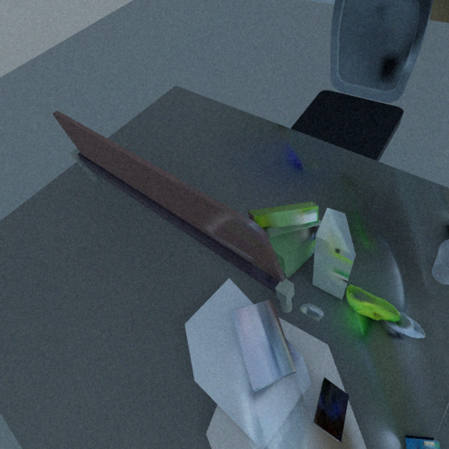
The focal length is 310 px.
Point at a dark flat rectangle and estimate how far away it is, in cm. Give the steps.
Pixel: (337, 402)
Opposite edges: (317, 406), (346, 412)
Size in the image = sqrt((346 - 317)^2 + (412 - 406)^2) = 30 px
Physical size ≈ 5.4 cm
Depth = focal length * physical size / size in the image = 310 * 5.4 / 30 = 55.8 cm
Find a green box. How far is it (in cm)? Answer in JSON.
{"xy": [284, 219], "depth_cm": 72.4}
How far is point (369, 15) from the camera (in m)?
1.373
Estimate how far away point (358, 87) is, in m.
1.645
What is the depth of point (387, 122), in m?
1.531
